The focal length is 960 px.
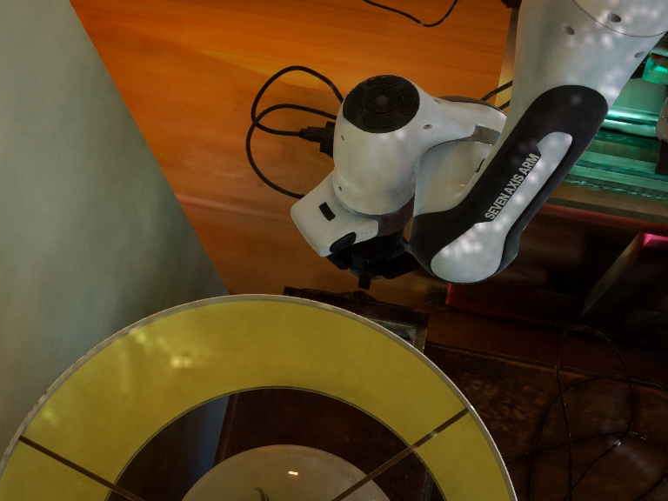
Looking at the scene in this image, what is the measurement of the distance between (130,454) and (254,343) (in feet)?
0.610

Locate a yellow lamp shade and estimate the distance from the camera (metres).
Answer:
(260,352), 0.666 metres

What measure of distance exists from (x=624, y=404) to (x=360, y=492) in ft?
1.579

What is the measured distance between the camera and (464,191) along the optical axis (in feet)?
2.755

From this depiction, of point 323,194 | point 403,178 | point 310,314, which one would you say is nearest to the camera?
point 310,314

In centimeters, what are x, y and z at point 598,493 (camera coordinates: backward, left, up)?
(-115.3, -31.5, -28.9)

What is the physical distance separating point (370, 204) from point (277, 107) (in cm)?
21.4

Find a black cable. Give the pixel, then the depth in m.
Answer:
[626, 375], 1.178 m

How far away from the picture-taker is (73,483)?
64.6 centimetres

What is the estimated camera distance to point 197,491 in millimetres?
843

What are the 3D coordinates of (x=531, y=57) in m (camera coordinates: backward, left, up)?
(-0.746, -0.152, 0.149)

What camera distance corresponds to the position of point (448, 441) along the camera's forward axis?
624mm

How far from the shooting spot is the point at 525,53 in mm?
752

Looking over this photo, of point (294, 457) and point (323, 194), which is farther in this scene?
point (323, 194)

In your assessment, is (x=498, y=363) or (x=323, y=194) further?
(x=498, y=363)

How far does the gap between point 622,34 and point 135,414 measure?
447 mm

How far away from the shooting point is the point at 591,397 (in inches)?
46.71

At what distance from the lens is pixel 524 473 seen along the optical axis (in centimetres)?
116.3

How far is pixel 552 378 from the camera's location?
1.195m
